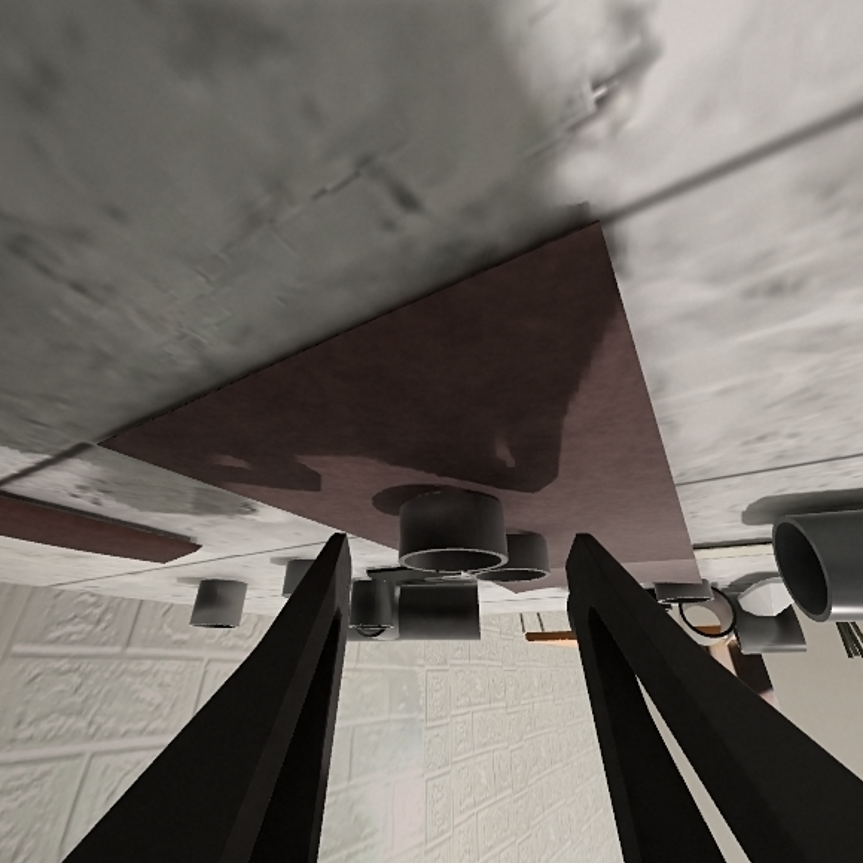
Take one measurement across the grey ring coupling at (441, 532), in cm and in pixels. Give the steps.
True span ≈ 2.8 cm
Edge pixels: (399, 532), (505, 532)
Span in the image = 505 - 399 = 106 px
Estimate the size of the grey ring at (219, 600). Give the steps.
True span ≈ 2.5 cm
Edge pixels: (195, 599), (242, 609)
Span in the image = sqrt((242 - 195)^2 + (609 - 599)^2) = 48 px
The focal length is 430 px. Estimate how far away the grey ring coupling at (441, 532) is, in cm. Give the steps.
Depth = focal length * true span / span in the image = 430 * 2.8 / 106 = 11.4 cm
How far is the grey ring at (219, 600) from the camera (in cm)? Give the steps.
Depth = focal length * true span / span in the image = 430 * 2.5 / 48 = 22.4 cm
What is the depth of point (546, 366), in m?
0.065
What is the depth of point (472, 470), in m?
0.100
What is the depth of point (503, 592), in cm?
27.2
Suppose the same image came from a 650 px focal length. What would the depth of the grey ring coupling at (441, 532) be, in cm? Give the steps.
Depth = focal length * true span / span in the image = 650 * 2.8 / 106 = 17.2 cm
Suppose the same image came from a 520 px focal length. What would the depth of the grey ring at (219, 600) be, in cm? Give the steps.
Depth = focal length * true span / span in the image = 520 * 2.5 / 48 = 27.1 cm
